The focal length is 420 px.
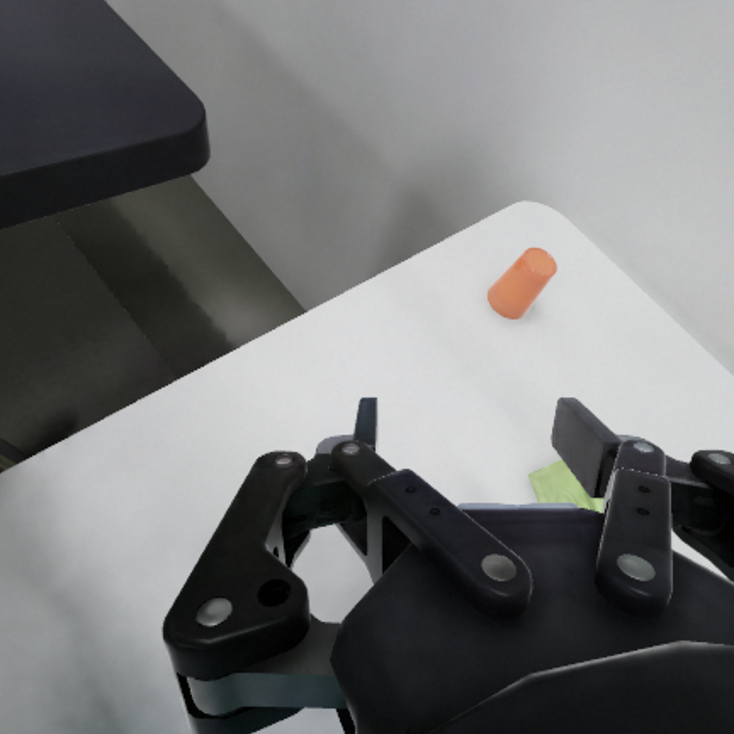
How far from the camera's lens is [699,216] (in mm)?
374

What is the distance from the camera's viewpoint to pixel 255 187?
3.269ft

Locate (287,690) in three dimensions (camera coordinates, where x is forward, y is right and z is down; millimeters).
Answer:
(69, -13, 56)

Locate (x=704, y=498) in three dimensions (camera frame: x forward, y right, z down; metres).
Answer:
(0.109, 0.094, 0.037)

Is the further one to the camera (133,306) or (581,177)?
(133,306)

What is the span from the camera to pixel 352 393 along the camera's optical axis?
0.302 m

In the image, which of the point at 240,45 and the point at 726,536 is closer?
the point at 726,536

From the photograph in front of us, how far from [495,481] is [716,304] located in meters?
0.306

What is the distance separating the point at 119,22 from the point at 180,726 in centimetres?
37.6

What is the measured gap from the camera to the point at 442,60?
49.8 centimetres

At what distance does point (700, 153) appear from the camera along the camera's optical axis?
35.4 centimetres

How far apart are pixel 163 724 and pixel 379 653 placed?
0.679 ft

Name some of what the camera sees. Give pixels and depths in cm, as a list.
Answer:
- orange cup (522, 272): 33.6 cm

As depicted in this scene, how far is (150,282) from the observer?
3.480 feet

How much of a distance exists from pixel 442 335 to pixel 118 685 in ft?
0.970

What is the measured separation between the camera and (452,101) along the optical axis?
51.2cm

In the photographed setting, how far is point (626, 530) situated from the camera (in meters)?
0.079

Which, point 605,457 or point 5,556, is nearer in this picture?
point 605,457
